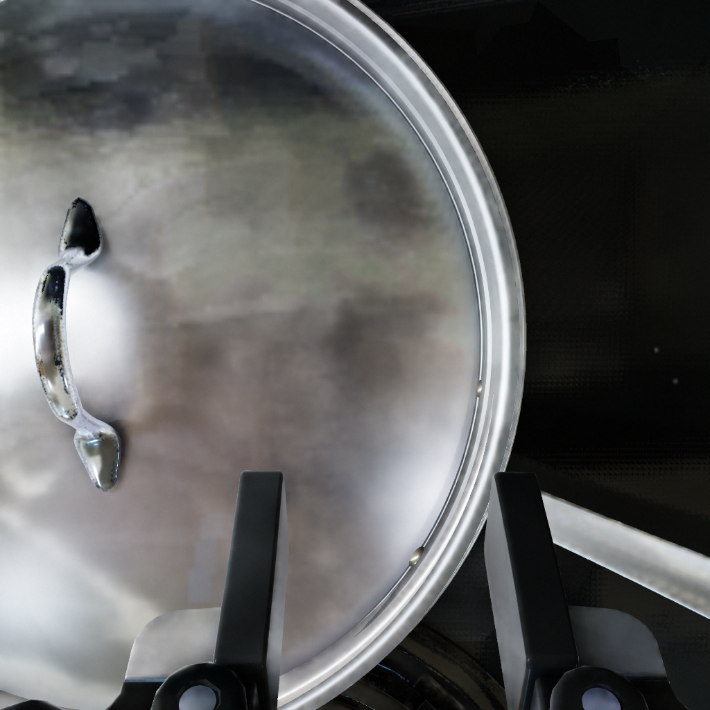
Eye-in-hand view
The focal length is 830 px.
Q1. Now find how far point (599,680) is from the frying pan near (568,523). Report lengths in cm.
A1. 19.1cm

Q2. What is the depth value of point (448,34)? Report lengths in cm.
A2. 36.2cm

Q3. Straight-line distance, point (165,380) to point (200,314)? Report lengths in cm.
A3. 2.7cm

